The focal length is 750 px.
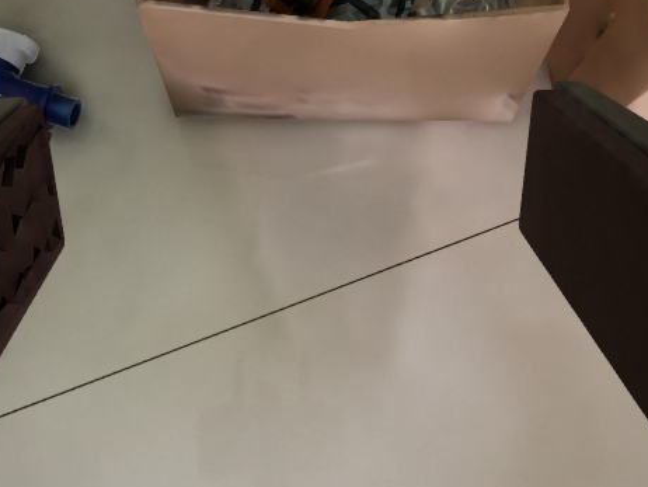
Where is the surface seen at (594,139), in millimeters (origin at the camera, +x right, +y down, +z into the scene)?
(27, -10, 75)

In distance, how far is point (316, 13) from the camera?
16.19 inches

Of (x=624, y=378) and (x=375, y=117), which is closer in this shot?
(x=624, y=378)

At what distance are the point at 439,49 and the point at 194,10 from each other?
0.122m

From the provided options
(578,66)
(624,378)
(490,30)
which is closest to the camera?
(624,378)

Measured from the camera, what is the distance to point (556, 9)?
1.138ft

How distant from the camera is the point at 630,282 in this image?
68 millimetres

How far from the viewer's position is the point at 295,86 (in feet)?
1.347

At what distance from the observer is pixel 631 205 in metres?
0.067

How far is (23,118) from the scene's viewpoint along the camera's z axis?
0.084 meters

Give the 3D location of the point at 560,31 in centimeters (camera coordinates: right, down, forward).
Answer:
(14.4, -12.9, 45.6)

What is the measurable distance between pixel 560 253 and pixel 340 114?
14.89 inches

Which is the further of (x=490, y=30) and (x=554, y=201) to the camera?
(x=490, y=30)

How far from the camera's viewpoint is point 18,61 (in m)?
0.439

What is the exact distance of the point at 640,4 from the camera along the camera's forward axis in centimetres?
36.4

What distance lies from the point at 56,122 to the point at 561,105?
0.398 m

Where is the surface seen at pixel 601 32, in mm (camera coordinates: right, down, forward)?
(150, -114, 406)

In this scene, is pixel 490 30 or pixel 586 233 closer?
pixel 586 233

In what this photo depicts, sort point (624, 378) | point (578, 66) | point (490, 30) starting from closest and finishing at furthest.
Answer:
point (624, 378)
point (490, 30)
point (578, 66)

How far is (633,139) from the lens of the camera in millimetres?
74

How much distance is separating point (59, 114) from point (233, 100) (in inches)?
4.01

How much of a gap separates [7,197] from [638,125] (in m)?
0.066
